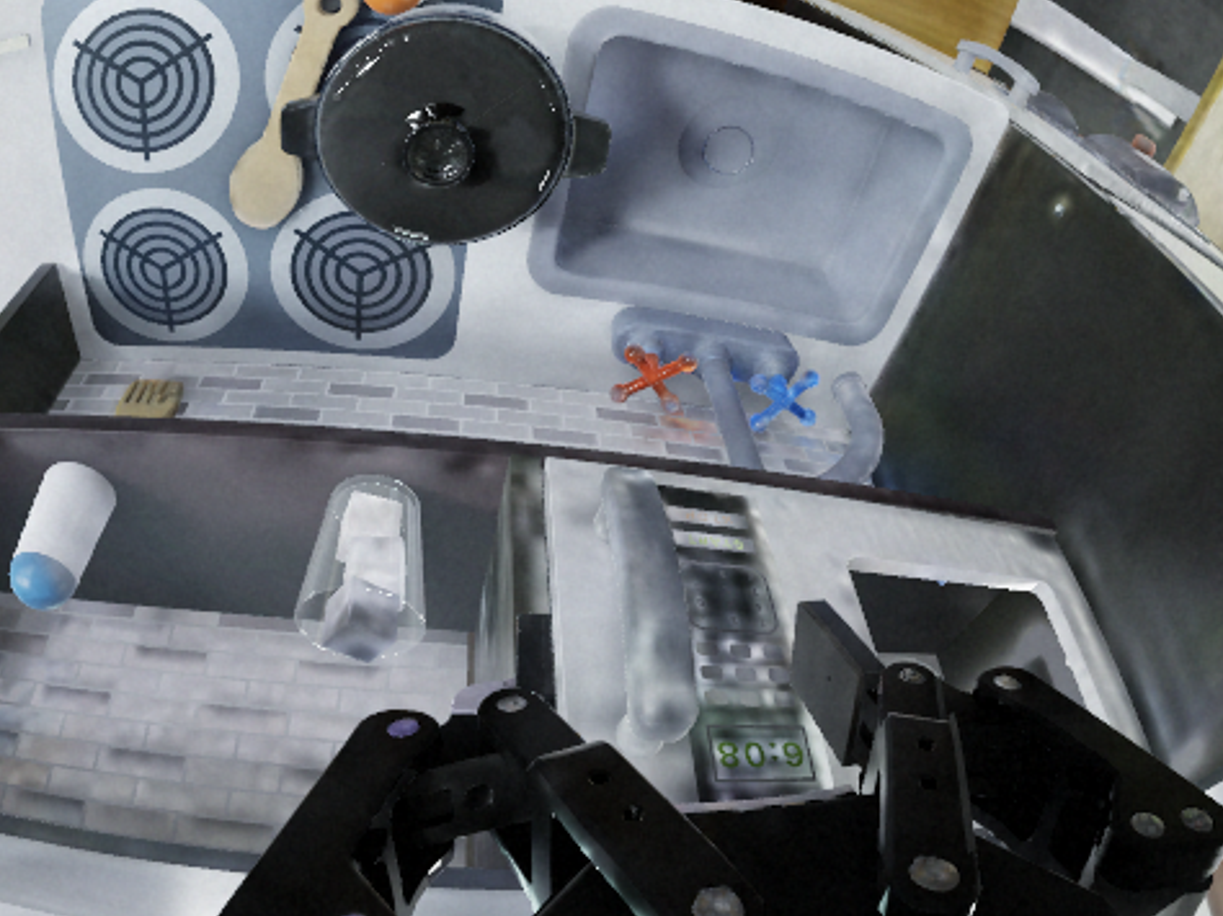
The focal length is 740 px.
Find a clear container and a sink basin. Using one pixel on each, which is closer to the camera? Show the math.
Clear container: at (390, 561), depth: about 25.6 cm
Sink basin: at (816, 189), depth: about 44.7 cm
Comparison: 25.6 < 44.7
Closer to the camera: clear container
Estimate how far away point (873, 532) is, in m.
0.289
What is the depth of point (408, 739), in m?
0.111
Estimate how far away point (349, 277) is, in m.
0.431
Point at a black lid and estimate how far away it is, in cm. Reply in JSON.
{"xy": [424, 86], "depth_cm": 27.4}
